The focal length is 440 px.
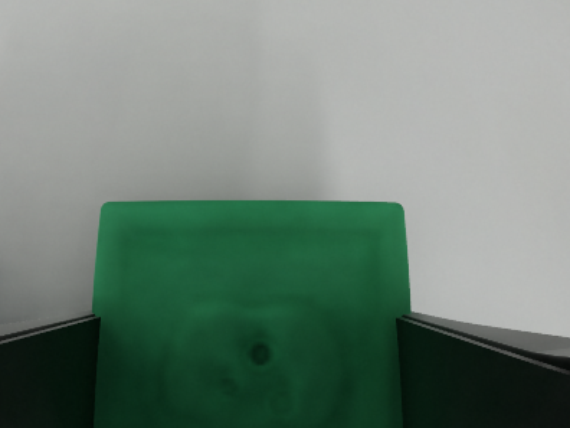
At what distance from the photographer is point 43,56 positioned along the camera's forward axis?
0.480ft

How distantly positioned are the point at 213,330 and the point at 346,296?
0.022 m

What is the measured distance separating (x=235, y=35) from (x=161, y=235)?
105mm

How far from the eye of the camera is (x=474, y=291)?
0.127m

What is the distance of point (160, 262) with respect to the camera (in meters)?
0.072

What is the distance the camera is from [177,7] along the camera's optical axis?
155mm

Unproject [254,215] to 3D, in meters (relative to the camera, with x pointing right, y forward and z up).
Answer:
(-0.005, 0.074, 0.000)

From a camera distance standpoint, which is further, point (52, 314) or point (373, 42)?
point (373, 42)

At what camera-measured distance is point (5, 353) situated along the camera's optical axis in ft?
0.129

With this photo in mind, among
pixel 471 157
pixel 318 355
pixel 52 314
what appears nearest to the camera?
pixel 318 355

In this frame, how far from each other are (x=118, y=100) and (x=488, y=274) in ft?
0.441

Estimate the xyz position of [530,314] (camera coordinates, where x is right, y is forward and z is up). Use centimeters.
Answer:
(8.0, 12.6, -3.1)

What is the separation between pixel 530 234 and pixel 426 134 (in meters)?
0.049

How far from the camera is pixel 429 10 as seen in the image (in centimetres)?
16.3

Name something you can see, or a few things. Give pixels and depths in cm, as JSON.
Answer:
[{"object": "green block", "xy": [258, 417], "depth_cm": 6.3}]

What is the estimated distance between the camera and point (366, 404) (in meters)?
0.066

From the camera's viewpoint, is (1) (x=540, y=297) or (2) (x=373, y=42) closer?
(1) (x=540, y=297)

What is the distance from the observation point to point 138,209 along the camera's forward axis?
7.3 centimetres
